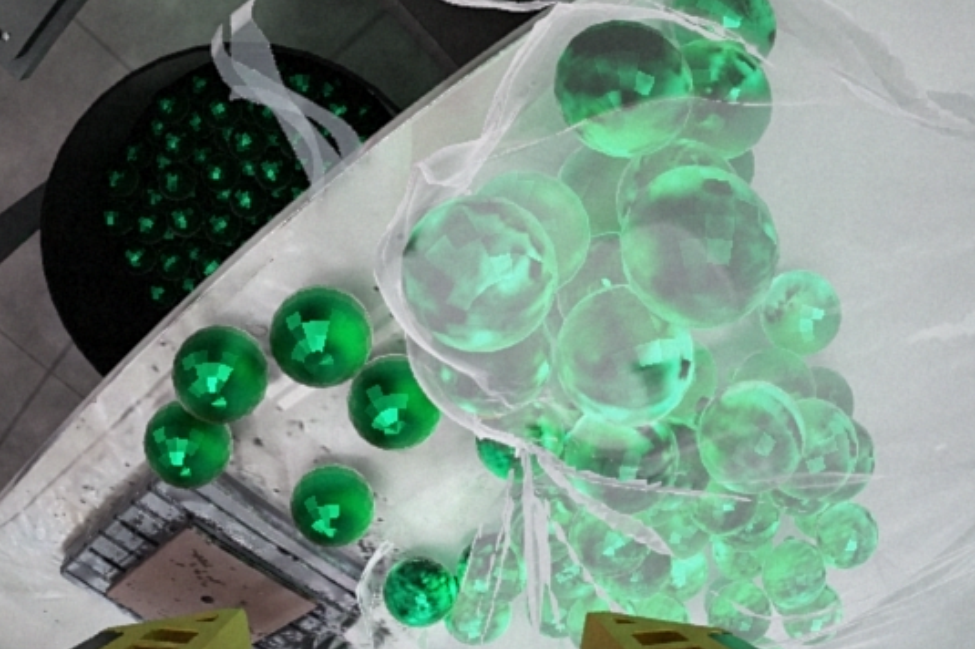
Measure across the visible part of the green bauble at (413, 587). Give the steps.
Physical size ≈ 5.0 cm
Edges: (391, 567), (446, 616)
Size in the image = √((446 − 391)² + (616 − 567)²) = 74 px
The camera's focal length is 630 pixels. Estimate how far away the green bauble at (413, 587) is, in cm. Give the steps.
Distance from the camera = focal length × physical size / size in the image = 630 × 5.0 / 74 = 42.6 cm
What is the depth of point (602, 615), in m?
0.135
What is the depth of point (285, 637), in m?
0.453
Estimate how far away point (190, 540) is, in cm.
36.9
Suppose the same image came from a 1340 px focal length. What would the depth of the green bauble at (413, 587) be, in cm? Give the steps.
Distance from the camera = focal length × physical size / size in the image = 1340 × 5.0 / 74 = 90.5 cm
